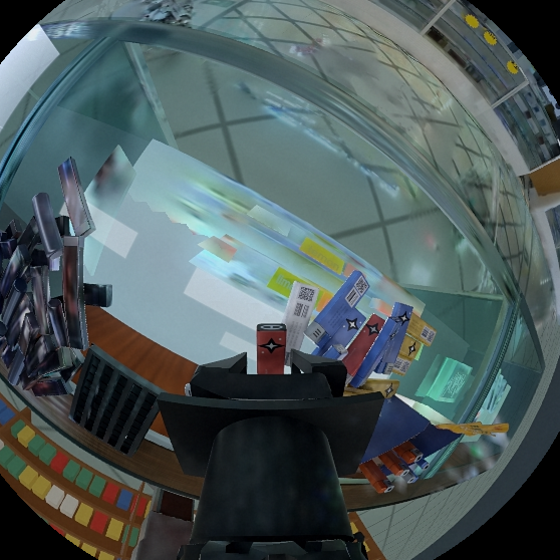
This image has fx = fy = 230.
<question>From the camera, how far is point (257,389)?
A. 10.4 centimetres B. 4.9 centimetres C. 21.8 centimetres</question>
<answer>A</answer>
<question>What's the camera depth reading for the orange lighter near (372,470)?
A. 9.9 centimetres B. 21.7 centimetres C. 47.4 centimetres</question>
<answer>B</answer>
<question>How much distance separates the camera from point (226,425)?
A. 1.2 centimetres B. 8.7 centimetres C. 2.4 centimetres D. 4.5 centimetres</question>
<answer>B</answer>
